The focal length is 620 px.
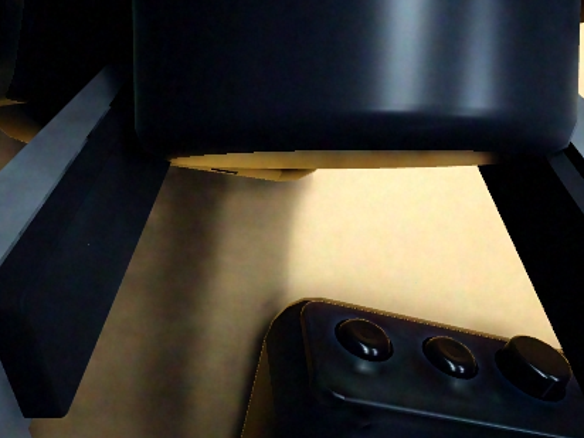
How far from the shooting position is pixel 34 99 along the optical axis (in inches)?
6.66

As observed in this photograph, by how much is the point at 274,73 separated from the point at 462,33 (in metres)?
0.01

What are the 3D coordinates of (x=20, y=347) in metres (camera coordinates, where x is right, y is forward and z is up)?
(-0.019, 0.044, -0.009)

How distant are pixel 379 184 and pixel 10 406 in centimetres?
22.3

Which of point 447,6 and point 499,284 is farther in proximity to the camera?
point 499,284

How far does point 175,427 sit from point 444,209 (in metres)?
0.14

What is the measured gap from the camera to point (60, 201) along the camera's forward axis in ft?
0.17

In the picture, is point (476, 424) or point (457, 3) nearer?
point (457, 3)

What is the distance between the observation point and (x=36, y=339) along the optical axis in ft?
0.14

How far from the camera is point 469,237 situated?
27.1 cm

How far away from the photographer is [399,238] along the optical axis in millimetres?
264

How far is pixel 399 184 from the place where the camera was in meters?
0.26

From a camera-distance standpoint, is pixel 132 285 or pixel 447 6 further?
pixel 132 285

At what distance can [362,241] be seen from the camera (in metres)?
0.26

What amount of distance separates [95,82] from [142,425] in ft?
0.66

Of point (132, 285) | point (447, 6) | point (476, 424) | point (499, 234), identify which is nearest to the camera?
point (447, 6)

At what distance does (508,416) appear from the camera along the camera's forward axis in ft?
0.70

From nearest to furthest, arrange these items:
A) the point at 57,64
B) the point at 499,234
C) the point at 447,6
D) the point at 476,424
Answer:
the point at 447,6
the point at 57,64
the point at 476,424
the point at 499,234

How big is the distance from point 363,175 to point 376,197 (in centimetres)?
1.1

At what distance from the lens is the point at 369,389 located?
0.665ft

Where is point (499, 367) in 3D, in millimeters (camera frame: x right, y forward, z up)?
(80, 239, -58)

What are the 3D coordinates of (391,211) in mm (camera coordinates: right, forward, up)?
(42, 262, 3)

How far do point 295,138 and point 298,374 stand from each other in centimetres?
17.4
